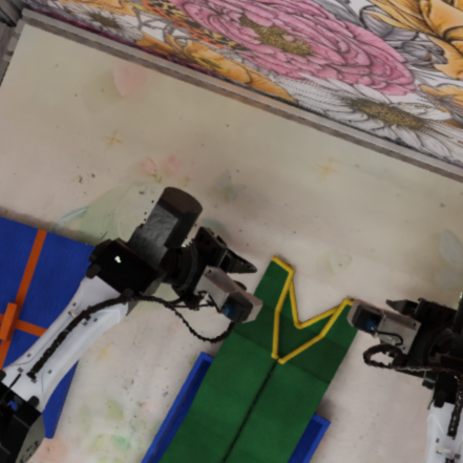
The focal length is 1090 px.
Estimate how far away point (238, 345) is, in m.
1.58
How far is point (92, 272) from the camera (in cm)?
136.1
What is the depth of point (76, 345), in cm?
132.9
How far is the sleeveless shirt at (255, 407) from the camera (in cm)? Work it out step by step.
Actual span ≈ 16.3 cm
Edges: (202, 379), (302, 433)
Apparent span = √((302 - 202)² + (433 - 379)²) = 114 px
Distance = focal length · actual span / apparent span = 1090 · 16.3 / 114 = 155.9 cm
